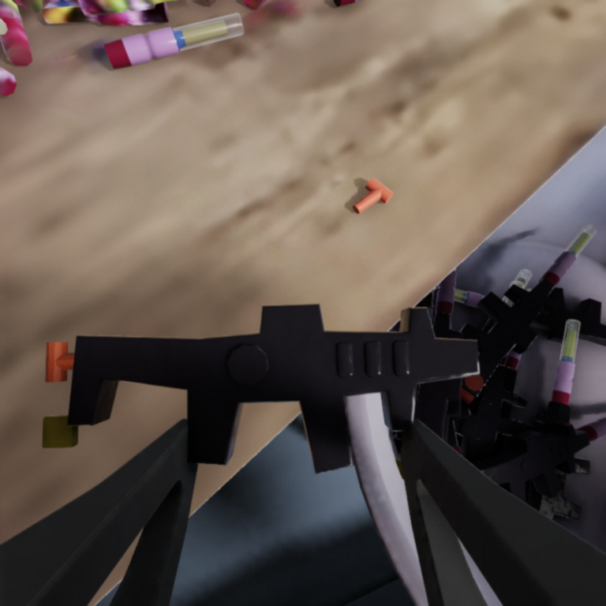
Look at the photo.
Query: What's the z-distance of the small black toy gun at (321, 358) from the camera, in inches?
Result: The distance between the lens and the small black toy gun at (321, 358) is 3.9 inches.
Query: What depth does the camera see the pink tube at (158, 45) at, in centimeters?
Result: The depth of the pink tube at (158, 45) is 18.4 centimeters.
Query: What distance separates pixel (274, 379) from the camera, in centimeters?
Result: Pixel (274, 379) has a depth from the camera of 10.0 centimeters.
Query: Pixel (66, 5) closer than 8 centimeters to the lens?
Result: No
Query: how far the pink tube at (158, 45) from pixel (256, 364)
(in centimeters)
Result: The pink tube at (158, 45) and pixel (256, 364) sit about 16.7 centimeters from each other.
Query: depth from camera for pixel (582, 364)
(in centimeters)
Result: The distance between the lens and pixel (582, 364) is 31.6 centimeters.
